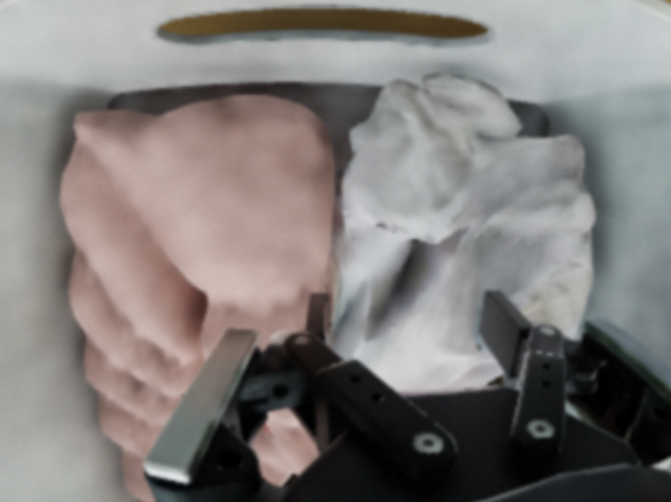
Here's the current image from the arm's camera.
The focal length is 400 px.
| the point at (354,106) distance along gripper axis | 65 millimeters |
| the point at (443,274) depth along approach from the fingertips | 6 millimeters |
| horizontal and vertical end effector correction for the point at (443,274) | right: 18 millimeters and up: 12 millimeters |
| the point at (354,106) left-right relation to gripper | left |
